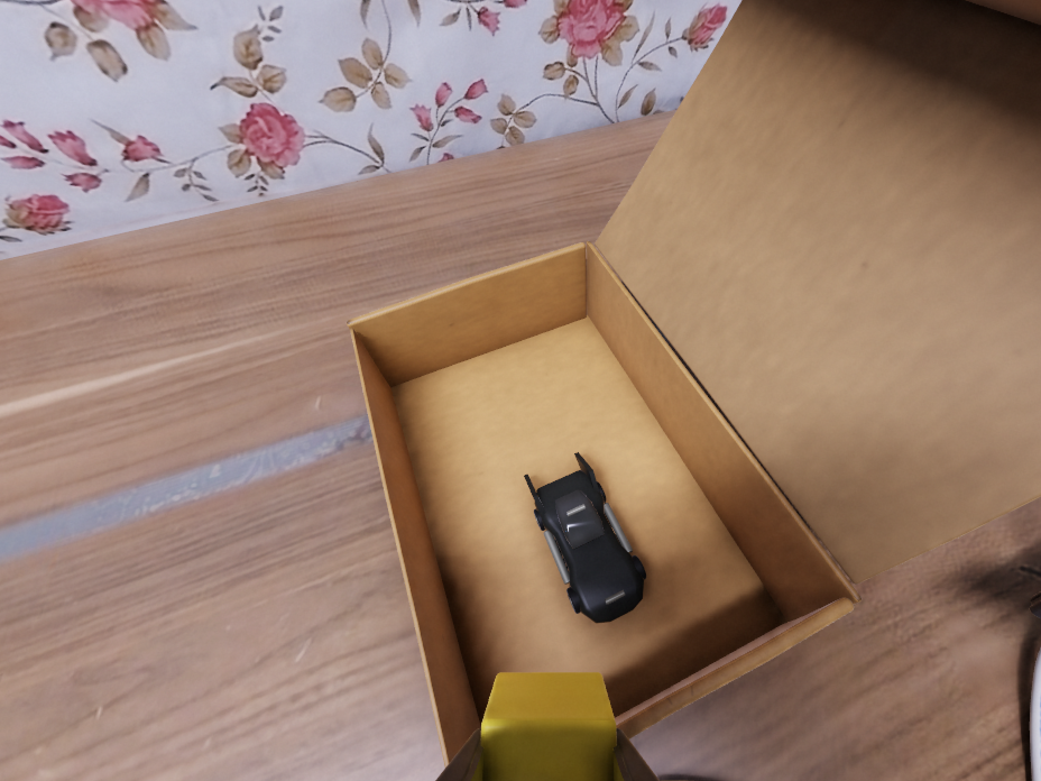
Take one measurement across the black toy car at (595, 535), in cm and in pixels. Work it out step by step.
True size ≈ 3.5 cm
Edge pixels: (551, 555), (620, 525)
Size in pixels = √((620 − 551)² + (555 − 525)²) = 75 px
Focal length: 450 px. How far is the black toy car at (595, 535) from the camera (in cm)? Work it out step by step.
Depth = focal length × true size / size in pixels = 450 × 3.5 / 75 = 21.0 cm
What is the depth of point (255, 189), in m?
0.400
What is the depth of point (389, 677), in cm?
19.5
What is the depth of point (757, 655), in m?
0.138
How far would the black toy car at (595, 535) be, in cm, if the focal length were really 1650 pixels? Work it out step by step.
Depth = focal length × true size / size in pixels = 1650 × 3.5 / 75 = 77.0 cm
